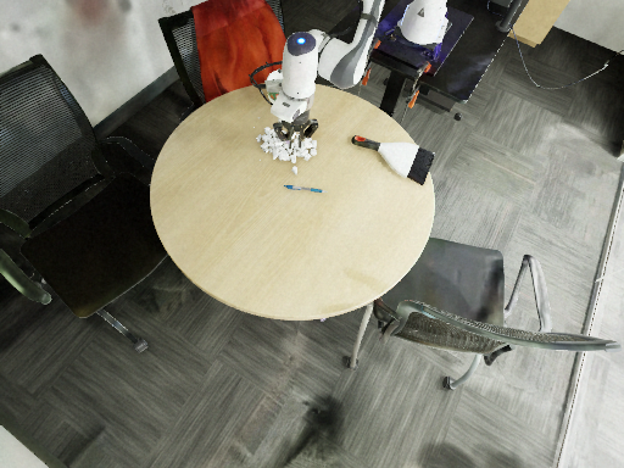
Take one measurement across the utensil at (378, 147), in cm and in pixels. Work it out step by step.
Actual size ≈ 28.5 cm
Edges: (352, 136), (428, 169)
Size in pixels = √((428 - 352)² + (169 - 136)²) = 83 px
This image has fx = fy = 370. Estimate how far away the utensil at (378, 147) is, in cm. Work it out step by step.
Depth = focal length × actual size / size in pixels = 370 × 28.5 / 83 = 127.0 cm
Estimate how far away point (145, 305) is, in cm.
169.5
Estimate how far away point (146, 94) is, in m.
2.22
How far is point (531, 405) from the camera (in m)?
1.62
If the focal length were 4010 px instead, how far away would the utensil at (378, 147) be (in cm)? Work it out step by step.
Depth = focal length × actual size / size in pixels = 4010 × 28.5 / 83 = 1376.9 cm
